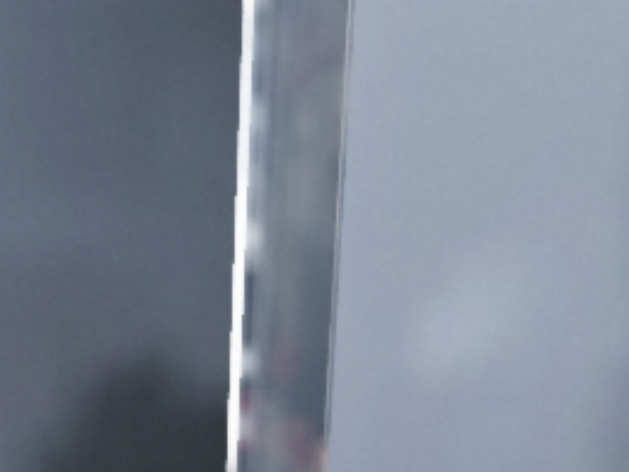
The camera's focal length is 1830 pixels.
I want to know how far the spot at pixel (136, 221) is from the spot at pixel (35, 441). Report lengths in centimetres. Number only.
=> 7.2
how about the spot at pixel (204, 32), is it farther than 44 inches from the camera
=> no
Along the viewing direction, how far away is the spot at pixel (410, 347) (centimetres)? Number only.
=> 7.5
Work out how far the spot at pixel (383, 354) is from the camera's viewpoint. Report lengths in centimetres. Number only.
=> 7.5
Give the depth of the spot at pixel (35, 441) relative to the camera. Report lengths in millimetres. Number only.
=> 485
